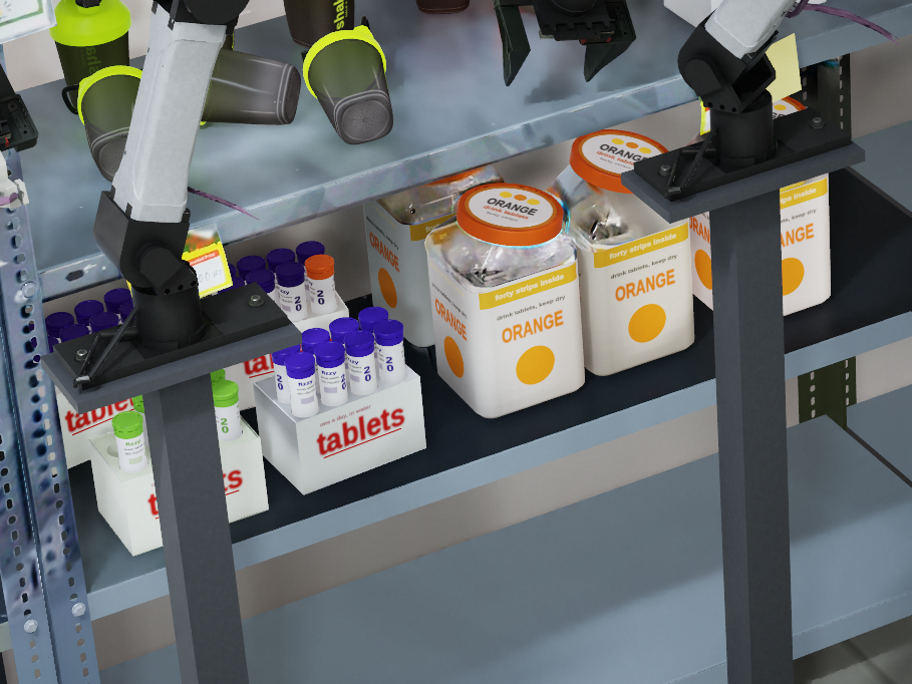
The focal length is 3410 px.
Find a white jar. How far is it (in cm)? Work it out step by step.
Location: (497, 305)
Edge pixels: (433, 320), (579, 306)
Apparent span = √((579 - 433)² + (320 - 306)²) = 147 px
Real span ≈ 16.7 cm
Depth = focal length × real span / apparent span = 3410 × 16.7 / 147 = 387.4 cm
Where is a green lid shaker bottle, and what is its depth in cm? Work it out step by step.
Location: (357, 86)
Edge pixels: (337, 40), (363, 143)
Apparent span = √((363 - 337)² + (143 - 40)²) = 106 px
Real span ≈ 11.5 cm
Depth = focal length × real span / apparent span = 3410 × 11.5 / 106 = 370.0 cm
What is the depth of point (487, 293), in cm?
365.6
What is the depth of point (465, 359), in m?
3.73
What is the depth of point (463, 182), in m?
3.81
